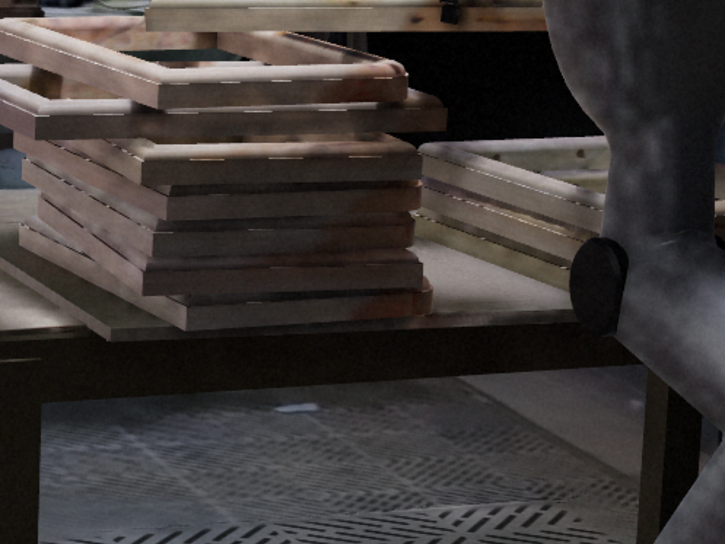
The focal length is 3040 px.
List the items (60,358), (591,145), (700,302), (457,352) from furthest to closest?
(591,145) > (457,352) > (60,358) > (700,302)

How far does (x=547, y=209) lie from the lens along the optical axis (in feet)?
11.594

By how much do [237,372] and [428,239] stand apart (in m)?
0.519

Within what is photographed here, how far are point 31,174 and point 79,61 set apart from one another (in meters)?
0.285

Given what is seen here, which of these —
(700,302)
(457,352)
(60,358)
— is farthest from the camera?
(457,352)

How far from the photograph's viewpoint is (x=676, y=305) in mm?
3063

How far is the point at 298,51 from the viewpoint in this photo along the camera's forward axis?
3.490 m

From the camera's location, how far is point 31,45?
345.9cm

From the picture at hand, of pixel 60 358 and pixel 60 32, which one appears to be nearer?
pixel 60 358

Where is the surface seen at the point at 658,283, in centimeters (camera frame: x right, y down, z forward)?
(30.2, 1.2, 309.9)

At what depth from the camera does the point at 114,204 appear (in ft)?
10.873

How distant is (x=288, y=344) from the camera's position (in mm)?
3357

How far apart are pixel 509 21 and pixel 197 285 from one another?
0.454 metres

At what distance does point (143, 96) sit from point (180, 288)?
20.5cm

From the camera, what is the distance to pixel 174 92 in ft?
10.392

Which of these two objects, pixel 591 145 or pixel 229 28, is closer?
pixel 229 28

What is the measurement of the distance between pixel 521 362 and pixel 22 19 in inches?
27.95

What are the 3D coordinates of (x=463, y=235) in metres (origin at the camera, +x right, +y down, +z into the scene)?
(0.123, -0.044, 3.707)

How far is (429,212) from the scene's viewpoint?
3787mm

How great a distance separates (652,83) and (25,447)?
0.768 m

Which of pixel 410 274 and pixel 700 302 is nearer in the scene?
pixel 700 302

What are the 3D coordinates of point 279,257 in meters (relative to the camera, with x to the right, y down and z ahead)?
(-0.089, -0.016, 3.239)

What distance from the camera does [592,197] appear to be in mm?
3465
